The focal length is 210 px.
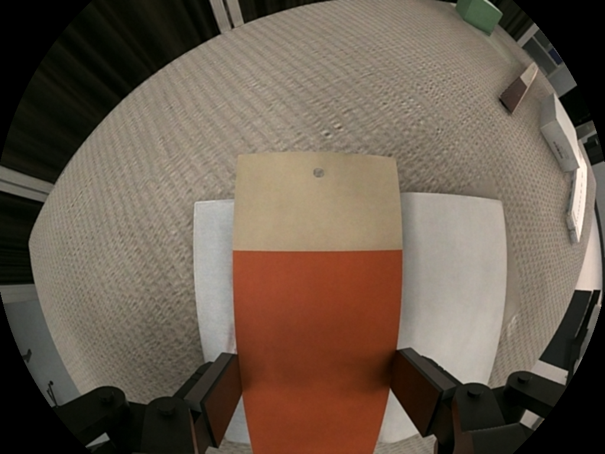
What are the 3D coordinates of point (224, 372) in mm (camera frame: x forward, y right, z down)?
(57, -26, 49)

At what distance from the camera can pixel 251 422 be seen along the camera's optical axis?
70 mm

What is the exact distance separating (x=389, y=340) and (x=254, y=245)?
6.7 cm

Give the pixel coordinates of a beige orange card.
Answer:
(286,240)

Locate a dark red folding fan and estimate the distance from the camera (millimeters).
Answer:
(505, 99), 150 millimeters

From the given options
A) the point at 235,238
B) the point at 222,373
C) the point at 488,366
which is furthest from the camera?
the point at 488,366

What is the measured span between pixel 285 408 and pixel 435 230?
0.135 metres

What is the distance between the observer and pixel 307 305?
7.6 cm

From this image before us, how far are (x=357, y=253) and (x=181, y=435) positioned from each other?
0.260 feet

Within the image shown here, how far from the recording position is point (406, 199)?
12.6 centimetres

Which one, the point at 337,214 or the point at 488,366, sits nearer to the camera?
the point at 337,214

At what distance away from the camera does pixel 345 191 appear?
8.0cm

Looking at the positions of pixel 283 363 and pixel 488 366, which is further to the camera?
pixel 488 366

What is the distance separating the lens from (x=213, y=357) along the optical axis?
122 mm

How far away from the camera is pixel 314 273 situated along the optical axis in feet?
0.253

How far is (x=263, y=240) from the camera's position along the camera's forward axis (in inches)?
3.10

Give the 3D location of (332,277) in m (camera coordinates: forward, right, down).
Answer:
(0.077, 0.011, 0.019)

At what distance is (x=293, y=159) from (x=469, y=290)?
15.6cm

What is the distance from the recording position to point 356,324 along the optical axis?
0.075 meters
